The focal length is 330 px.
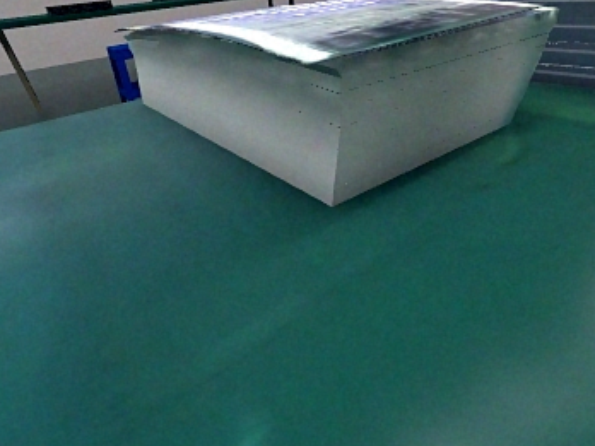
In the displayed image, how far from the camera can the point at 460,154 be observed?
167 mm

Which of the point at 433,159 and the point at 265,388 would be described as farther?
the point at 433,159

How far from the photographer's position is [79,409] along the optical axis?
7.4 cm

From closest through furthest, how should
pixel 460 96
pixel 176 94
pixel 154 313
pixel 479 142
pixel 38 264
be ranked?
pixel 154 313 → pixel 38 264 → pixel 460 96 → pixel 479 142 → pixel 176 94

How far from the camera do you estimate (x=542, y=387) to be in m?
0.073

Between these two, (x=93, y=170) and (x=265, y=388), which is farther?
(x=93, y=170)

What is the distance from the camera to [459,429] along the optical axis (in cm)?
6.7

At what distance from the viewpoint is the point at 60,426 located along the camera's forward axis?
7.1 centimetres

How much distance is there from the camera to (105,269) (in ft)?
0.375

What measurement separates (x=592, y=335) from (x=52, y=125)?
0.334 meters

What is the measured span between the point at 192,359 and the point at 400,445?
5.2 centimetres

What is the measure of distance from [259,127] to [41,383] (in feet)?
0.408

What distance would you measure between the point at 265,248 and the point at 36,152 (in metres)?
0.191

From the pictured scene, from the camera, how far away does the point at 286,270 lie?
10.8cm

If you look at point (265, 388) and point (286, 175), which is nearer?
point (265, 388)

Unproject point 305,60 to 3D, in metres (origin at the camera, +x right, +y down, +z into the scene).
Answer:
(0.002, -0.044, 0.092)

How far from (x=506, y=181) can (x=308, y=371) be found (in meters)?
0.119

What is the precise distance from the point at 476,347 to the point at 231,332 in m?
0.062

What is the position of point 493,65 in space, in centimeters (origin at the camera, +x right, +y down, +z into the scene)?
(8.8, -7.0, 15.6)

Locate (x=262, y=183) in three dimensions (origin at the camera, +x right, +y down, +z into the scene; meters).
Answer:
(-0.017, -0.018, 0.157)

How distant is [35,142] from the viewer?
228 mm

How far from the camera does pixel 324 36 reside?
0.379ft

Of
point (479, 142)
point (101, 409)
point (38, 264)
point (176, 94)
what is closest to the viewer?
point (101, 409)
